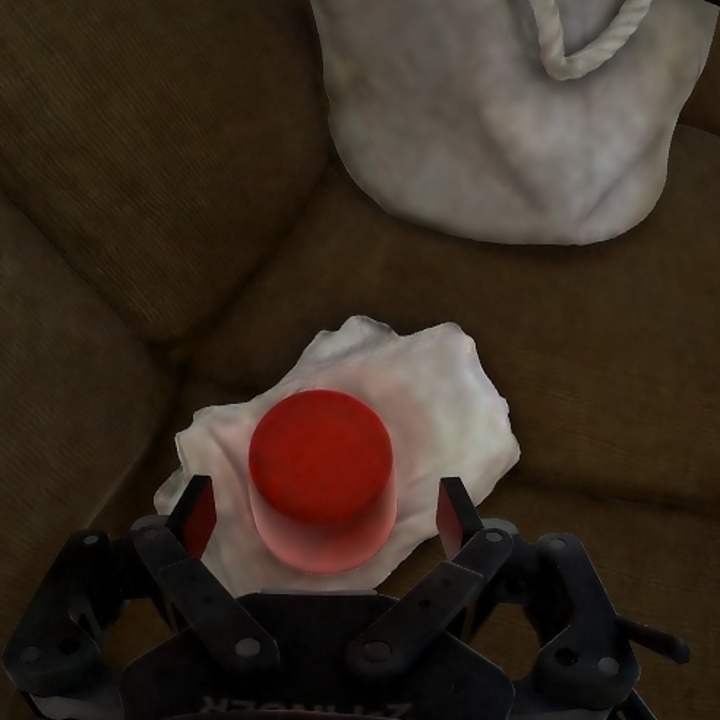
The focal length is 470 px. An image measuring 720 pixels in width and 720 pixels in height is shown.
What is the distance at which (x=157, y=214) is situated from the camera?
0.952 feet

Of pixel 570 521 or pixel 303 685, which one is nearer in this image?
pixel 303 685

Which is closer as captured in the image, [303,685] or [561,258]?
[303,685]

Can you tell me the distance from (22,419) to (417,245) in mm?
308

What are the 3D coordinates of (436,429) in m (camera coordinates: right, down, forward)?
(0.044, 0.040, 0.263)

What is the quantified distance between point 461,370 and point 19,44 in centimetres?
33.8

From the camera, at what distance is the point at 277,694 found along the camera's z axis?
0.245 feet

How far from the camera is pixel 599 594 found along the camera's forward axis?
0.097 metres

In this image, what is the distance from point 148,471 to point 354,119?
1.083ft

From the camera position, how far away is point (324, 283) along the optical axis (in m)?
0.355

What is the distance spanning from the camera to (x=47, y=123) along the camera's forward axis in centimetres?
21.4

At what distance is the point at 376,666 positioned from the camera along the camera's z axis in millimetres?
77

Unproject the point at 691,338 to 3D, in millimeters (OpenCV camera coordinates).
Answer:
(246, -15, 287)

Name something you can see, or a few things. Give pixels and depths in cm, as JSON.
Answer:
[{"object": "red cup", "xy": [346, 489], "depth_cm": 16.6}]

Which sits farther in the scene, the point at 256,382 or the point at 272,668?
the point at 256,382

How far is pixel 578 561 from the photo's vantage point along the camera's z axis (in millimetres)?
111

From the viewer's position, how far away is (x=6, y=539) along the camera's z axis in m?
0.166

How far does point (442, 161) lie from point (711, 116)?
49.7cm
